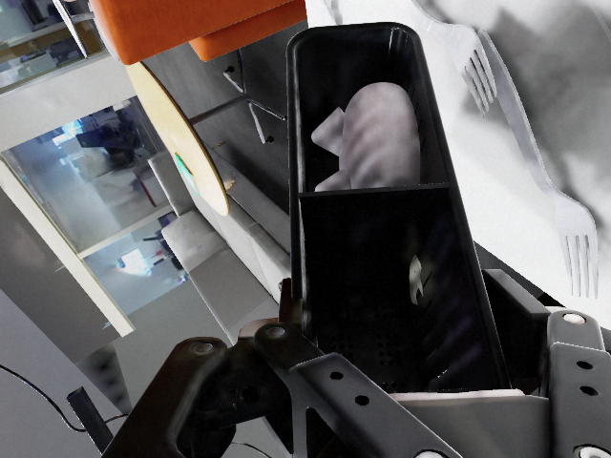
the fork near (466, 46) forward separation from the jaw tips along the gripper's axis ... 11.2 cm
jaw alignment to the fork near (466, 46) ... Right by 6.3 cm, up by 10.0 cm
